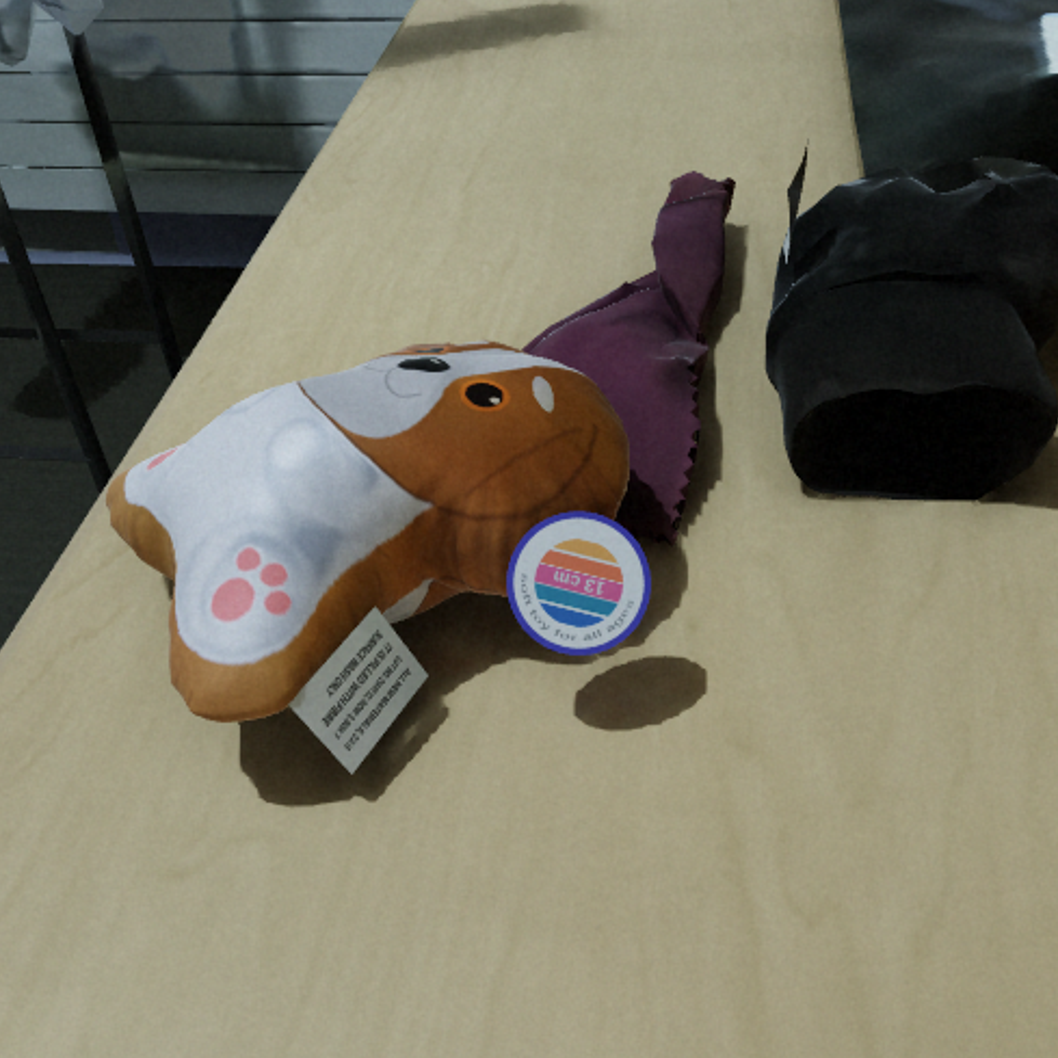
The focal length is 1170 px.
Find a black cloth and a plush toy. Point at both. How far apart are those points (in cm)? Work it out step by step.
Black cloth: pixel (879, 275), depth ≈ 33.6 cm
Plush toy: pixel (373, 468), depth ≈ 26.6 cm
Offset in the image plane ≈ 15.1 cm
Depth offset = 33.6 - 26.6 = 7.0 cm
Total distance = √(offset in the image plane² + depth offset²) = √(15.1² + 7.0²) = 16.6 cm
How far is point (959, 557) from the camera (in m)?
0.315
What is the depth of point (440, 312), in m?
0.427
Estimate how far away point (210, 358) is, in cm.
41.5
